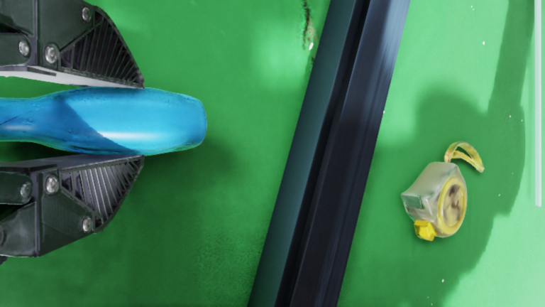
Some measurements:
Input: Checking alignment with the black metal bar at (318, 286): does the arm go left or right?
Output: Right for the black metal bar at (318, 286).
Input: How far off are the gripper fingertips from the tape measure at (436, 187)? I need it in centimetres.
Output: About 28.3 cm from the tape measure at (436, 187).
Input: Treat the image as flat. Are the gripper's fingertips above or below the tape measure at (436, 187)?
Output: In the image, the gripper's fingertips are above the tape measure at (436, 187).
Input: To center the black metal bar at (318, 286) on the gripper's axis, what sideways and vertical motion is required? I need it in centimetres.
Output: It's 8.3 cm to the right and 10.2 cm down in the gripper's frame.
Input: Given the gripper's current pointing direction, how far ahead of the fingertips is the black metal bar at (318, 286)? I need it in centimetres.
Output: Close to 9.6 cm.
